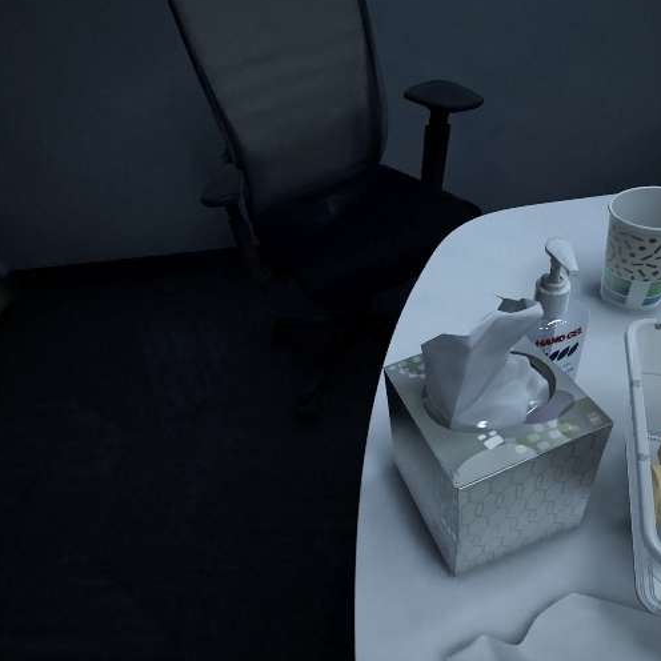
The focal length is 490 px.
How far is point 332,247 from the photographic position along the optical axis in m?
1.106

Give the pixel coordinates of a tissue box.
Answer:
(471, 523)

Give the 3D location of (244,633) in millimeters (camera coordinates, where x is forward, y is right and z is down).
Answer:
(1035, -183, 644)

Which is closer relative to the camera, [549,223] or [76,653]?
[549,223]

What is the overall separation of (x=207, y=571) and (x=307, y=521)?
0.257 meters

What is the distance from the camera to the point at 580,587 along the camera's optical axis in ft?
1.164

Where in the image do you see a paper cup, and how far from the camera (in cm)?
(629, 237), 48.9 cm

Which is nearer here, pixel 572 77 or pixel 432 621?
pixel 432 621

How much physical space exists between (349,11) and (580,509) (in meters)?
1.299

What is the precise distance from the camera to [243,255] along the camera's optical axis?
1186 mm

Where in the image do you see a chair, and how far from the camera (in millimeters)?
(336, 245), 1108 millimeters

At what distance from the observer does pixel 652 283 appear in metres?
0.512

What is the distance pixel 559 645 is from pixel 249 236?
98.7 centimetres

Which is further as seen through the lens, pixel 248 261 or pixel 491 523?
pixel 248 261

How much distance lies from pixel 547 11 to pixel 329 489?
4.893ft

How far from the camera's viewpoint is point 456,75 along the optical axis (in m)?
1.549

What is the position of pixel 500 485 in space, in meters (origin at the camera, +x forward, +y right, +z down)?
(0.303, 0.106, 0.097)

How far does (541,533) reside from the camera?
0.372m

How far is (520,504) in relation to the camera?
12.93 inches

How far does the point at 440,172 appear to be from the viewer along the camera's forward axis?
1299 millimetres
